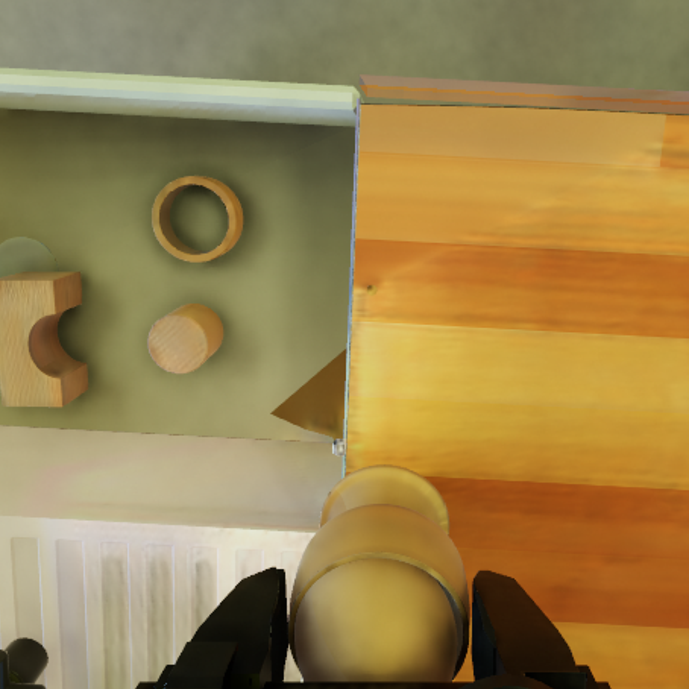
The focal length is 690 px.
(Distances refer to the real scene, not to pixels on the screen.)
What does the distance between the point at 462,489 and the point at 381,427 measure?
40mm

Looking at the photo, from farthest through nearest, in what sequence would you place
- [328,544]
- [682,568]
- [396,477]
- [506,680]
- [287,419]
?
[287,419]
[682,568]
[396,477]
[328,544]
[506,680]

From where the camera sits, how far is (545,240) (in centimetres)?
24.4

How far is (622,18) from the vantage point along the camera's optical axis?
0.706 meters

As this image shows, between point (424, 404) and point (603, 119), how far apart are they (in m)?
0.121

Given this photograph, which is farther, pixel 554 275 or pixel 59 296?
pixel 59 296

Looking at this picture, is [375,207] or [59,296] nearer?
[375,207]

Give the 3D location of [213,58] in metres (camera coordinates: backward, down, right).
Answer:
(-0.750, -0.310, -0.141)

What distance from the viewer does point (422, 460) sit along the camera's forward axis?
0.267 m

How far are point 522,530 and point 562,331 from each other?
81 millimetres

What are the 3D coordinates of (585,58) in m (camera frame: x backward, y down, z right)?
(-0.719, -0.308, 0.259)

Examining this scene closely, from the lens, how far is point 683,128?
0.231m

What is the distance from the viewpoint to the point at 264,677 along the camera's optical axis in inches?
5.95

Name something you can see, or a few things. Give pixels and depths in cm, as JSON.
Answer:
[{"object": "wooden ring", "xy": [160, 222], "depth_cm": 33.1}, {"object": "wooden arch", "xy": [44, 358], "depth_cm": 34.6}]

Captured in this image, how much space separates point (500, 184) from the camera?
24.0cm

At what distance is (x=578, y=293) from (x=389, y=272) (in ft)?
0.229

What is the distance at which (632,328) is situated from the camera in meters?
0.249

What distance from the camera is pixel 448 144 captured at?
0.238 meters
